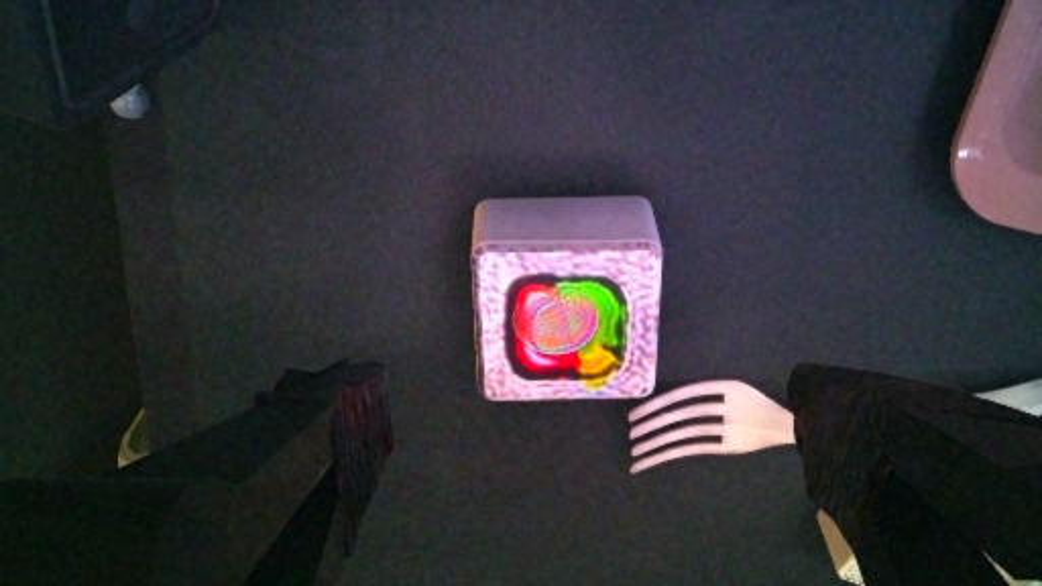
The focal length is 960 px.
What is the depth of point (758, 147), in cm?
19.7
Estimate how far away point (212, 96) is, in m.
0.190
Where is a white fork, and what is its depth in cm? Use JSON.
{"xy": [756, 426], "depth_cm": 23.1}
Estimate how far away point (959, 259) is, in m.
0.211
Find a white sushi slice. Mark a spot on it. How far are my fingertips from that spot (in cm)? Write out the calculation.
Where the fingertips would meet: pixel (589, 389), depth ≈ 15.9 cm
White sushi slice: pixel (564, 336), depth ≈ 19.5 cm
Ahead = object depth - fingertip depth = 19.5 - 15.9 = 3.6 cm
Right of the fingertips ≈ -0.2 cm
Down from the fingertips ≈ -0.7 cm
Straight-line distance = √(ahead² + right² + down²) = √(3.6² + (-0.2)² + (-0.7)²) = 3.7 cm
